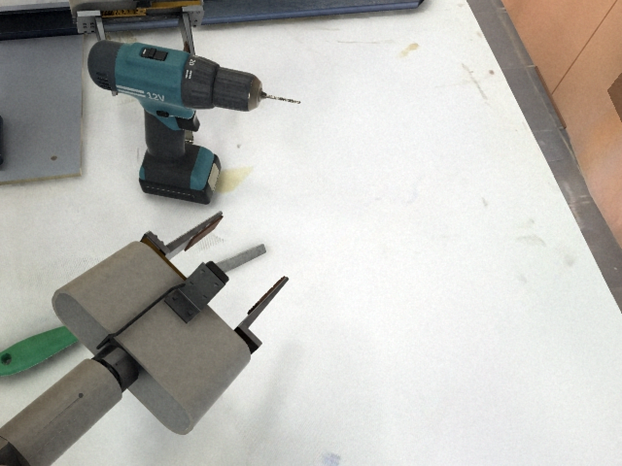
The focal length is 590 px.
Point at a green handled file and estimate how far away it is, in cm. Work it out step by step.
Position in the image: (25, 356)
Endpoints: (28, 336), (41, 361)
Span in the image = sqrt((41 - 28)^2 + (361 - 336)^2) = 28 px
Actual span ≈ 2.9 cm
Depth = focal length * actual span / span in the image = 590 * 2.9 / 28 = 61.1 cm
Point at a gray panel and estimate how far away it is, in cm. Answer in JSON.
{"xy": [40, 69], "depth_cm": 82.6}
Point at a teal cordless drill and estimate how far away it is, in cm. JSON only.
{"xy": [159, 92], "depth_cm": 57.4}
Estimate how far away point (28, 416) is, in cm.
39.6
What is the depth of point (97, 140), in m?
0.772
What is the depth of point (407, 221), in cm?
73.0
